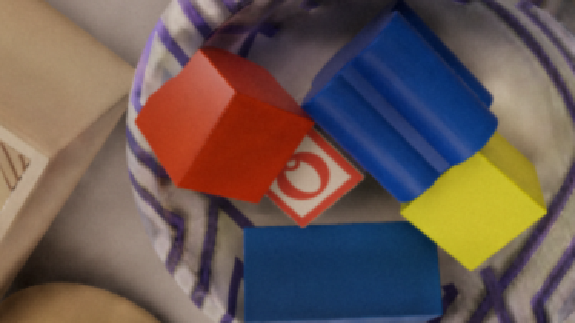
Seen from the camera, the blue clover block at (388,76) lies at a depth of 15.7 cm.
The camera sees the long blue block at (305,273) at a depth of 19.0 cm.
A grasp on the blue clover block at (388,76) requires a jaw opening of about 4.7 cm.
